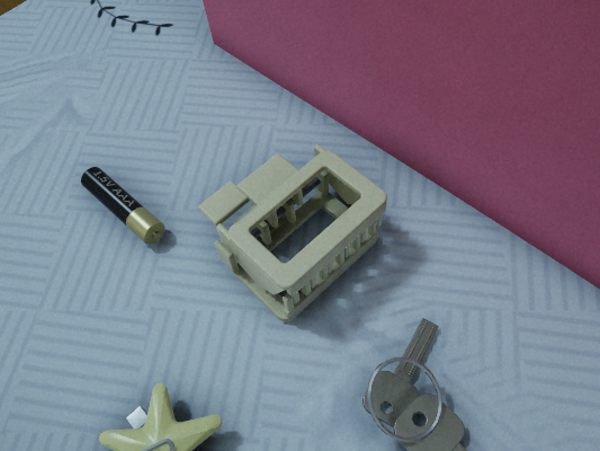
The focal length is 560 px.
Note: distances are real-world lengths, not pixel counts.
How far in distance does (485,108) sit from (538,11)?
4.1cm

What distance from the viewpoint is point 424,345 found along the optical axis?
0.625ft

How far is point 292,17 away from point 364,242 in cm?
9.2

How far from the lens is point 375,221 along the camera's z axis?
0.654ft

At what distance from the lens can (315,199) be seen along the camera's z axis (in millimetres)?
222

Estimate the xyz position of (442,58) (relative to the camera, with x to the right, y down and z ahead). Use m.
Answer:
(0.045, -0.052, 0.176)

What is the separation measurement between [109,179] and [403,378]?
5.45 inches

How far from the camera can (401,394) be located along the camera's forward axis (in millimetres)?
183

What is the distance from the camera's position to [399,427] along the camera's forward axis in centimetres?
17.5

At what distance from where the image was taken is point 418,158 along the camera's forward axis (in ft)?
0.731

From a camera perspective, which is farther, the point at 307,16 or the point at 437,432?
the point at 307,16

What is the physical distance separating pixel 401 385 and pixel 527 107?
9.5cm

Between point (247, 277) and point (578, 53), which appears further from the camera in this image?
point (247, 277)

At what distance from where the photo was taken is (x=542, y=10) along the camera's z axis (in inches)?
5.55

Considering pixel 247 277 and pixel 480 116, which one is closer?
pixel 480 116

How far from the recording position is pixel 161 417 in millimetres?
175

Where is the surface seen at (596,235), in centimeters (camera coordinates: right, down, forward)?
(9.6, 0.3, 18.3)
